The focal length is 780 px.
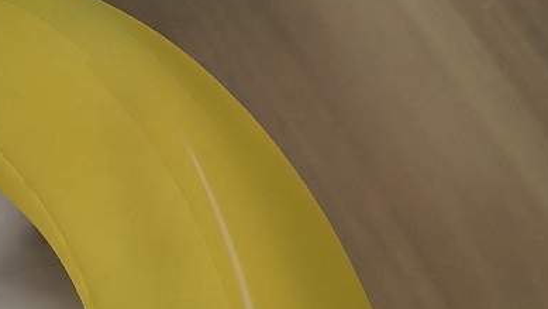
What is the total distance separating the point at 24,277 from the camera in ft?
0.58

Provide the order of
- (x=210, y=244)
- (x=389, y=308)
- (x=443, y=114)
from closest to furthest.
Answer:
(x=210, y=244) → (x=389, y=308) → (x=443, y=114)

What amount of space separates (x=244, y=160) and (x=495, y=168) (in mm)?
117

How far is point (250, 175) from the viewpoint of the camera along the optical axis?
93 millimetres

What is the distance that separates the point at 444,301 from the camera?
18.0 cm

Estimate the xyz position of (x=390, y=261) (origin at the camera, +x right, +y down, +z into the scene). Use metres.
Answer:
(0.027, 0.025, 0.184)

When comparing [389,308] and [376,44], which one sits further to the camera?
[376,44]

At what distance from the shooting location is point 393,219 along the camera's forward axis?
7.42 inches

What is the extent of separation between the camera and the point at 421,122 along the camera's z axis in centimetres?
20.0

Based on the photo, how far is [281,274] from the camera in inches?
3.31

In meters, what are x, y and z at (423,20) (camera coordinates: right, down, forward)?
(0.040, -0.036, 0.214)

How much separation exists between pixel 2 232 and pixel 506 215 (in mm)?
121

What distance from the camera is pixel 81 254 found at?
92 millimetres

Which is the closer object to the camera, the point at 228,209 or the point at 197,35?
the point at 228,209

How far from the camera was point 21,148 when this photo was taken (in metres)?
0.10

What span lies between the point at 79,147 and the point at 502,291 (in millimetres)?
120

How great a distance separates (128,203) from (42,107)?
0.75 inches
